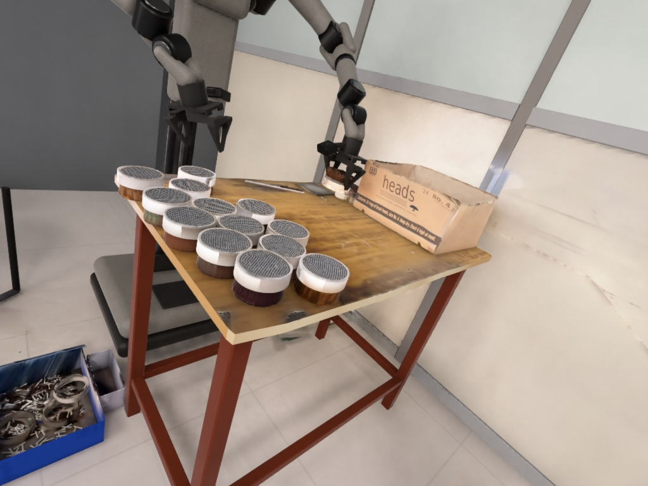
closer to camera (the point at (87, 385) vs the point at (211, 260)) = The point at (211, 260)
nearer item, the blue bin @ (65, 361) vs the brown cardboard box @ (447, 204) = The brown cardboard box
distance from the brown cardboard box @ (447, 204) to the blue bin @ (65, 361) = 128.7cm
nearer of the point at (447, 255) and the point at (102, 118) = The point at (447, 255)
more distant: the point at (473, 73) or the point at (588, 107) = The point at (473, 73)
